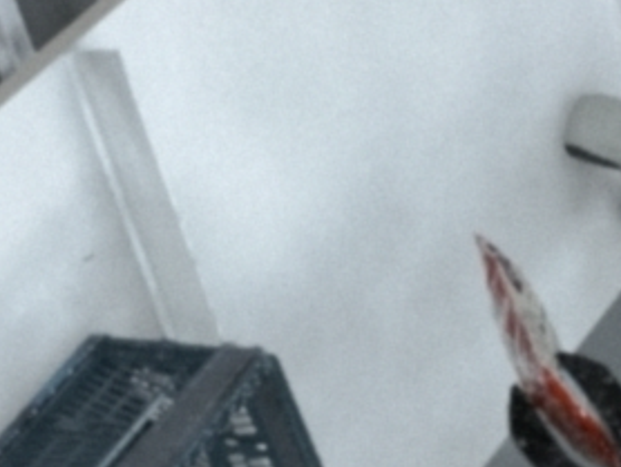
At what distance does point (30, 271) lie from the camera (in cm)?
186.2

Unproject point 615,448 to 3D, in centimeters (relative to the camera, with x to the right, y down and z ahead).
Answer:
(22.6, 15.9, 196.5)

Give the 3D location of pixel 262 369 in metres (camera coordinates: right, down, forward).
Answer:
(-0.033, 0.093, 1.813)

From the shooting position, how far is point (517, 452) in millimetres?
3892

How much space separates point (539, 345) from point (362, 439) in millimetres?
320

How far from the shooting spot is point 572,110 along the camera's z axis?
2459mm

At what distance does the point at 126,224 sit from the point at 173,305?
0.251 ft

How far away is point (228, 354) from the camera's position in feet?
6.00

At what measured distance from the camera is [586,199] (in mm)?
2497

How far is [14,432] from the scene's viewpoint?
1.83 m

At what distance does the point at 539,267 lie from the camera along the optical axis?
243.3cm

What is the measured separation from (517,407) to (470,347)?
335mm

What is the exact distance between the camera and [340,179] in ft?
7.11

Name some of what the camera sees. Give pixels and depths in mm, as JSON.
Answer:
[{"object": "white divider strip", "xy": [190, 298], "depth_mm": 1963}, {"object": "light grey handheld scanner", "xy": [602, 135], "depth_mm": 2440}]
